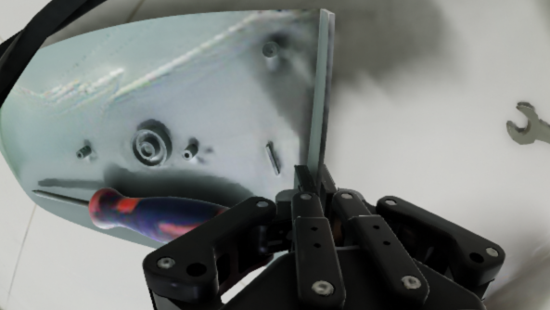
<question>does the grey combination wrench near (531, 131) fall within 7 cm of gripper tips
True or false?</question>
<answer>false</answer>
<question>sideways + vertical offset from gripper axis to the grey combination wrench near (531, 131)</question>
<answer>17.5 cm right, 3.9 cm up</answer>
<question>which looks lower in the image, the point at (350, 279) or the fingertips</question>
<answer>the point at (350, 279)</answer>
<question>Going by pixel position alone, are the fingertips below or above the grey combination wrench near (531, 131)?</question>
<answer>below</answer>
